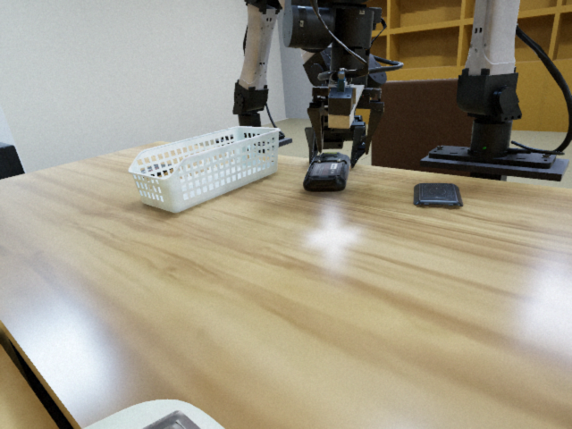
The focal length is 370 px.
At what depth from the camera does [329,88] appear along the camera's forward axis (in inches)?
19.40

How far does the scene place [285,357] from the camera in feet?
0.895

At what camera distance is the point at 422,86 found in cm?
117.0

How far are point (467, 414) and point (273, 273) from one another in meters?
0.210

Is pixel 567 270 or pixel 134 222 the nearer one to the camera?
pixel 567 270

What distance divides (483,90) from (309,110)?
28.9 cm

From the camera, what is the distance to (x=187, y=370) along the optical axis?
0.270 m

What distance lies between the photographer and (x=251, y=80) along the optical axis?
0.948 metres

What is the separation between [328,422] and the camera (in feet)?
0.728

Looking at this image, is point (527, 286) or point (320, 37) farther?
point (320, 37)

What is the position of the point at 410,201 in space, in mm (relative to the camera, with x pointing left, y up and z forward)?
(-178, 18, 528)

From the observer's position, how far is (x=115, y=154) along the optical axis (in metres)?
1.046

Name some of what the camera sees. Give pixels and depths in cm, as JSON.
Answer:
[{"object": "black handheld scanner", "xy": [311, 181], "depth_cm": 58.6}, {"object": "white plastic basket", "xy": [227, 176], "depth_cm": 62.5}, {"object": "black battery cover", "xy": [446, 195], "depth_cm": 51.4}]

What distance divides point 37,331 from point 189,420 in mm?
219

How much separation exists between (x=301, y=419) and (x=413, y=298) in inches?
5.91

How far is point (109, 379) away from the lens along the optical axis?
0.269 meters

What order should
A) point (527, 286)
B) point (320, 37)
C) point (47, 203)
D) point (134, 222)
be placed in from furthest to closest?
point (47, 203), point (134, 222), point (320, 37), point (527, 286)

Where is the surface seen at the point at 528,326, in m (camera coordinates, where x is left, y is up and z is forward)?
(-0.183, -0.085, 0.280)
